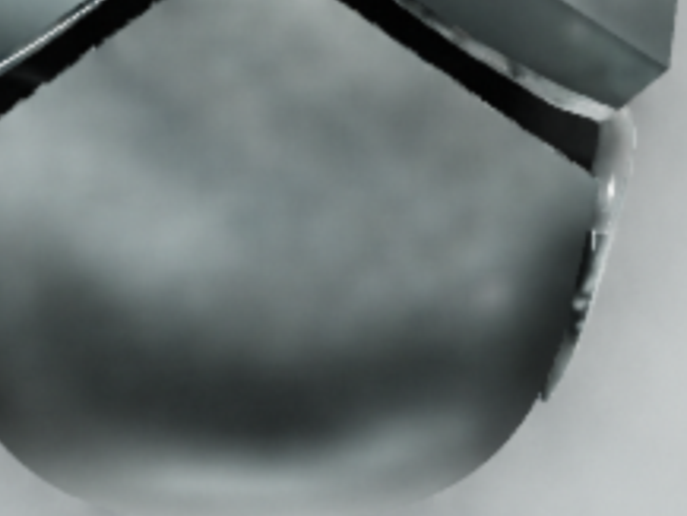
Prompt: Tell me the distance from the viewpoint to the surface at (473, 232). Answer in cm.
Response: Somewhere near 10.3 centimetres.

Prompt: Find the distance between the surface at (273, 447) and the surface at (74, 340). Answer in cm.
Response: Estimated: 2.1 centimetres.

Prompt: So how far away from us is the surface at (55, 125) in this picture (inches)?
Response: Approximately 3.8 inches.

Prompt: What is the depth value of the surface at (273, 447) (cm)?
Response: Roughly 11.5 centimetres.

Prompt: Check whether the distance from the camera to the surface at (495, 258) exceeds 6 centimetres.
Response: yes

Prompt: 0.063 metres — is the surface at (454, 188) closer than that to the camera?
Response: no

